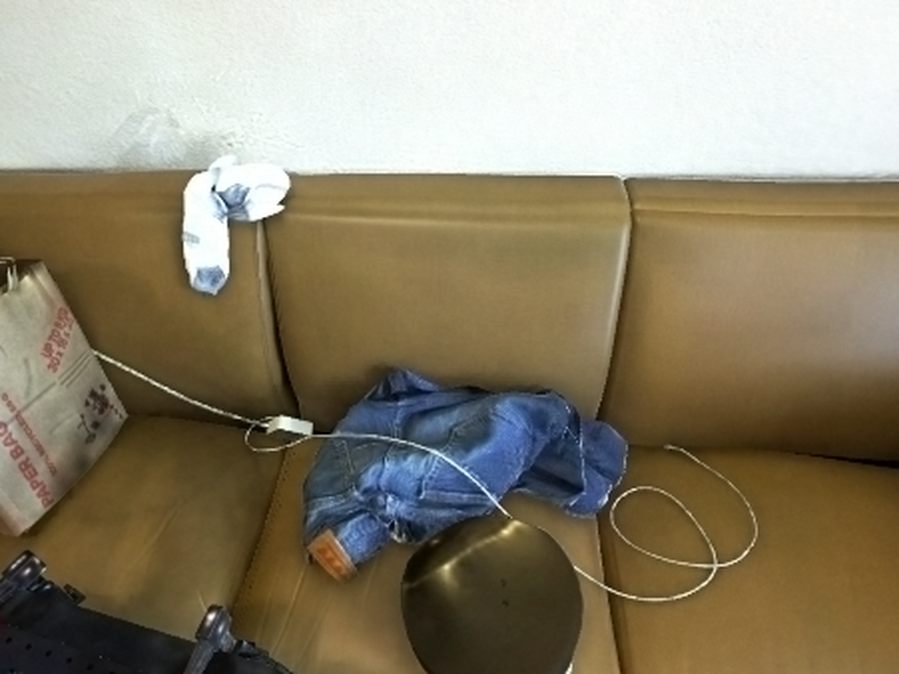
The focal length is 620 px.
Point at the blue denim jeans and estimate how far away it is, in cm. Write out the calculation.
Pixel: (491, 431)
Opposite edges: (301, 494), (585, 418)
Span in the image = sqrt((585 - 301)**2 + (494 - 418)**2) = 294 px
True span ~ 48.2 cm
Distance from the camera = focal length * true span / span in the image = 620 * 48.2 / 294 = 101.6 cm
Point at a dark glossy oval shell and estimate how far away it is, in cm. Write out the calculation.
Pixel: (483, 623)
Opposite edges: (403, 616), (582, 616)
Span in the image = 582 - 403 = 179 px
True span ~ 24.6 cm
Distance from the camera = focal length * true span / span in the image = 620 * 24.6 / 179 = 85.2 cm
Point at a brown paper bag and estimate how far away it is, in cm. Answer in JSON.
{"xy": [64, 413], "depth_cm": 109.0}
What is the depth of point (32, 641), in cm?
64.8
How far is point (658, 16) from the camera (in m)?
0.858
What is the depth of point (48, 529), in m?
1.059
